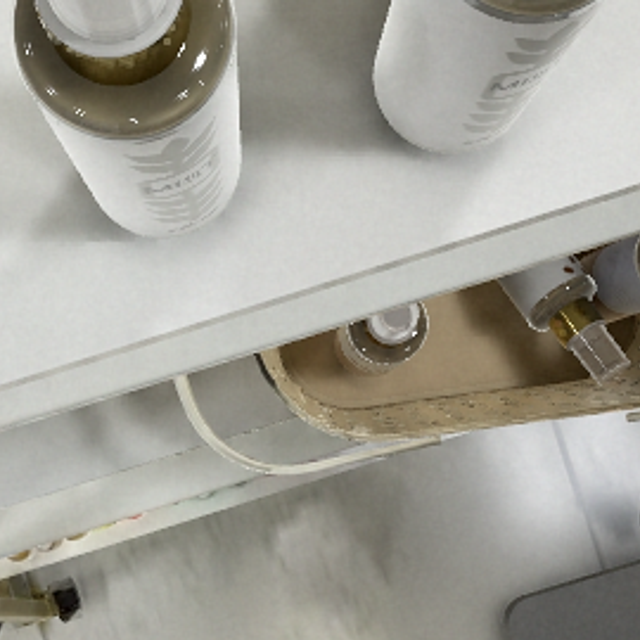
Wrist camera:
How far apart sideways are the gripper tips and the spot at pixel [506, 62], and in what direction (centimetres)? Roughly is fine.
5 right
What is the distance that the fingertips are from the spot at pixel [202, 178] (centimetres)? Roughly is fine.
19
how far is the spot at pixel [506, 62] in front of gripper along the direction its pointing
Answer in centimetres. Roughly is fine.
17
